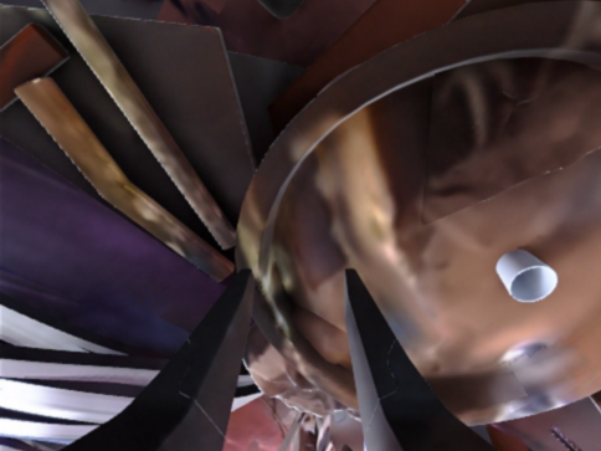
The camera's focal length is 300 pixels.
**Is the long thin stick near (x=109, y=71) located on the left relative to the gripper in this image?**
Yes.

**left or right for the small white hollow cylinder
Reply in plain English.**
Right, I think.

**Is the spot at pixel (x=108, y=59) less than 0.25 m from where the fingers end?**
Yes.

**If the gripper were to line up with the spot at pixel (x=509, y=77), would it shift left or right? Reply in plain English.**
Easy: right.

